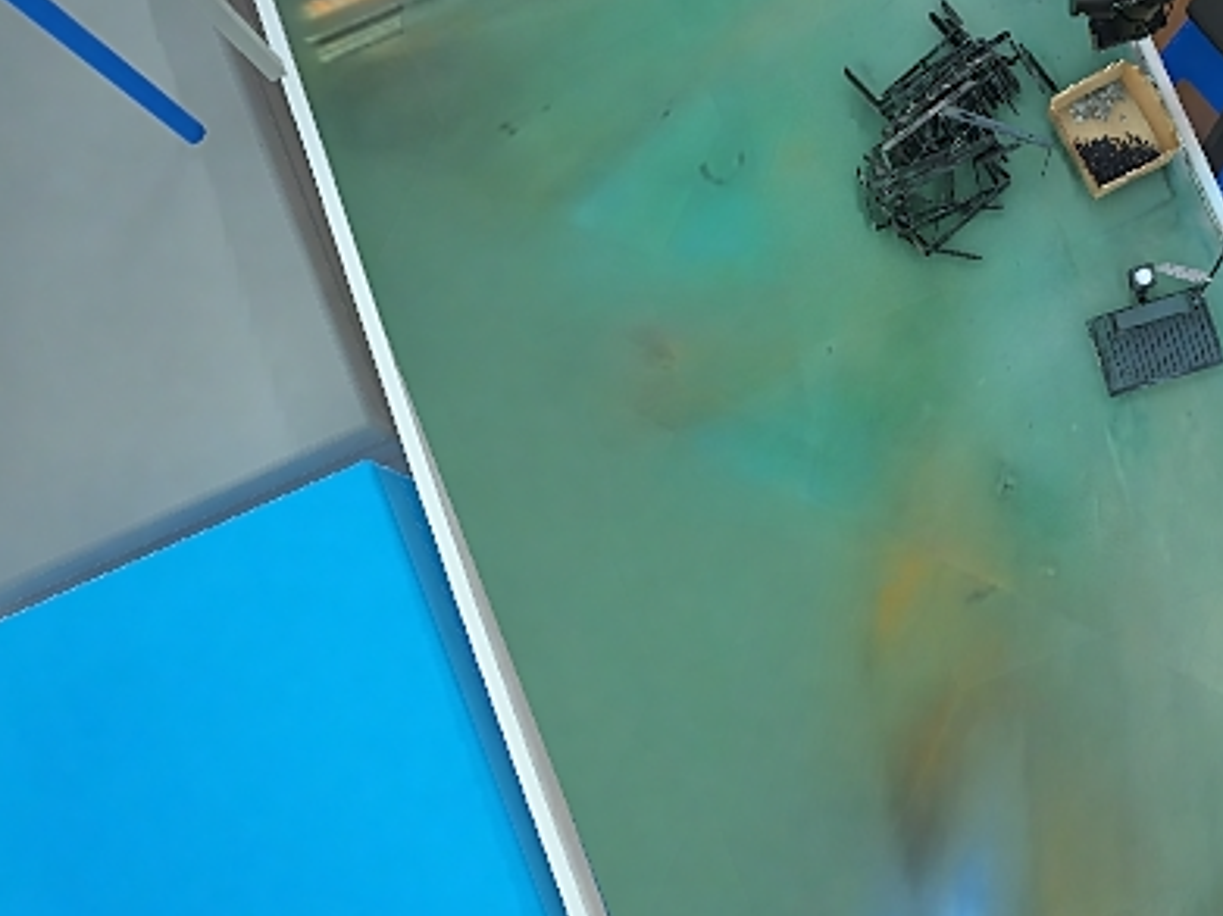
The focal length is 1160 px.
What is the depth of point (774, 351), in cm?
186.9
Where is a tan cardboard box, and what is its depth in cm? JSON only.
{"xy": [1140, 98], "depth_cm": 180.5}
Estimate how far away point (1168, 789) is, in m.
1.774
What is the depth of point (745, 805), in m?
1.844
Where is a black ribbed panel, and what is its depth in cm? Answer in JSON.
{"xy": [1149, 361], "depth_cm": 178.1}
